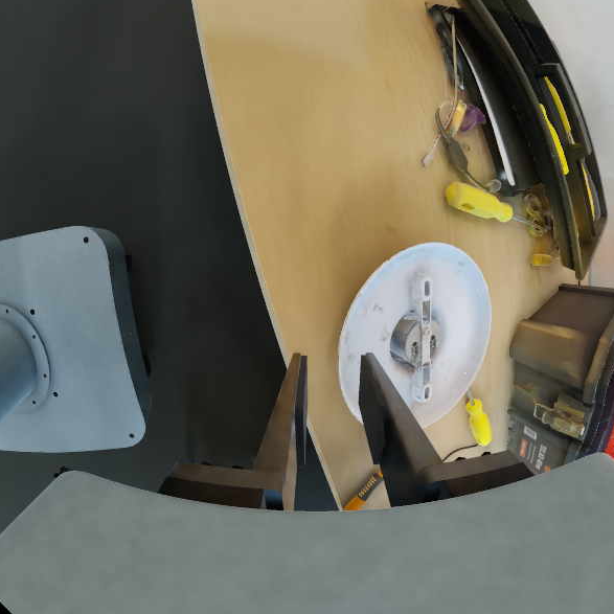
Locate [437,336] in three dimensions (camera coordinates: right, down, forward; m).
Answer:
(0.096, 0.022, 0.208)

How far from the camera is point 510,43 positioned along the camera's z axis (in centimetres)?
18.3

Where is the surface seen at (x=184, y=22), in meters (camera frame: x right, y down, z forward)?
(-0.437, -0.975, 0.652)

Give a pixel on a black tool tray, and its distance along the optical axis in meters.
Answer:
[499,38], 0.154 meters

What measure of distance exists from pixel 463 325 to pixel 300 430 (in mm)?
180

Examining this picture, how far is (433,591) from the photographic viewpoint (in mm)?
27

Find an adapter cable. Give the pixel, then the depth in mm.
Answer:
[463,161], 225 mm

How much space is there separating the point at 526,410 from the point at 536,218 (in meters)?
0.26

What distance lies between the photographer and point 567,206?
0.716ft

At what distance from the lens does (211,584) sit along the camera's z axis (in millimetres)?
30

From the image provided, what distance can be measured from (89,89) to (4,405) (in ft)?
3.06

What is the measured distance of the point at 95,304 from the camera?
0.50 metres

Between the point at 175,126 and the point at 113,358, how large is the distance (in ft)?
2.28

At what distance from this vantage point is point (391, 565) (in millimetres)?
33

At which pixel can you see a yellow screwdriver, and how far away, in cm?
(478, 204), 22.7 cm

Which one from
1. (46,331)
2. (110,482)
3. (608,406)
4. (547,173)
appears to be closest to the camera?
(110,482)

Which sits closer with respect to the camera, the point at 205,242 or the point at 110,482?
the point at 110,482

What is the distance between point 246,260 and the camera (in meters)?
0.92

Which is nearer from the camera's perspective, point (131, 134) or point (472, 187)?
point (472, 187)

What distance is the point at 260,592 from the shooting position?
0.03 meters
